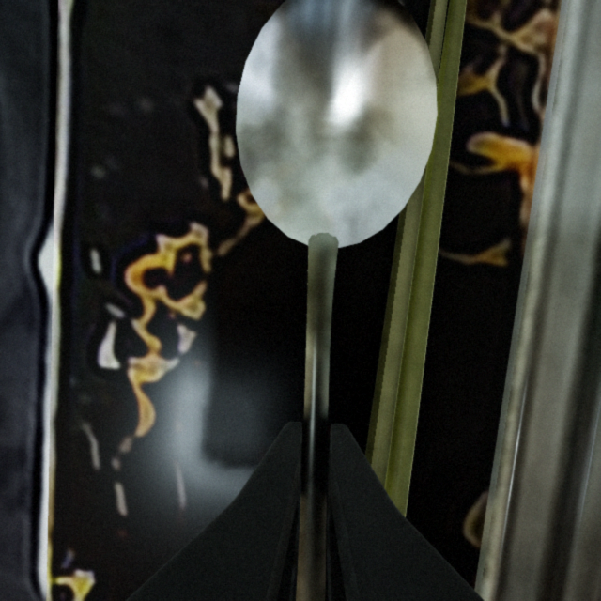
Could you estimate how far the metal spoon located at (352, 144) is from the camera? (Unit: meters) 0.101 metres
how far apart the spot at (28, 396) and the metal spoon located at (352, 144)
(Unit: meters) 0.117 metres
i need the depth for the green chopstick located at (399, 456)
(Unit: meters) 0.141 metres
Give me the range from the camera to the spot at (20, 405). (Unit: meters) 0.150 metres
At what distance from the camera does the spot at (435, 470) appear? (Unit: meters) 0.149 metres
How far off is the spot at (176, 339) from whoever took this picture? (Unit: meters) 0.146 metres
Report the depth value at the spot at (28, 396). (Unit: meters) 0.149 metres
